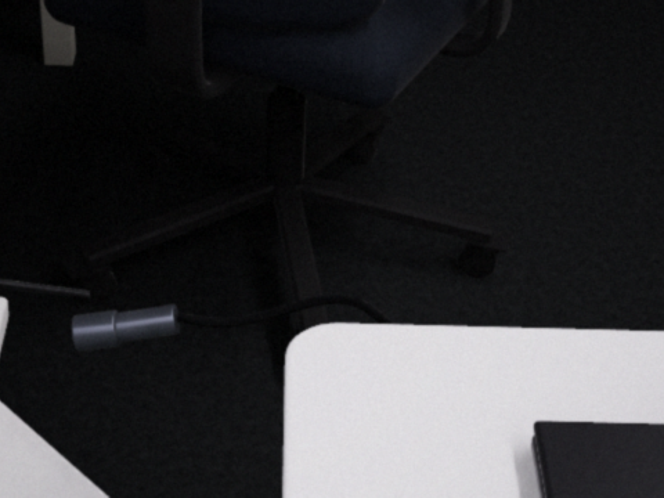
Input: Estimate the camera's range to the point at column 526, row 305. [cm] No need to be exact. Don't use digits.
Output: two hundred twenty-six centimetres
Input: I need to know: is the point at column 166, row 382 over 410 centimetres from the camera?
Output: nope
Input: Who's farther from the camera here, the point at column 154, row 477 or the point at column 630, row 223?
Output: the point at column 630, row 223
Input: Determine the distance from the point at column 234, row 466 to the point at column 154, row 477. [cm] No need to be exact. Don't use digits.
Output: ten centimetres
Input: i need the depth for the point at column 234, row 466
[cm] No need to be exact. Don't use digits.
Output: one hundred ninety-six centimetres
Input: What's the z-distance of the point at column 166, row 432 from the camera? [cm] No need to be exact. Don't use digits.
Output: two hundred one centimetres
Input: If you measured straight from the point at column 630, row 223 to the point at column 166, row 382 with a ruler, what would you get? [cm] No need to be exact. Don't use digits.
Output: seventy-nine centimetres
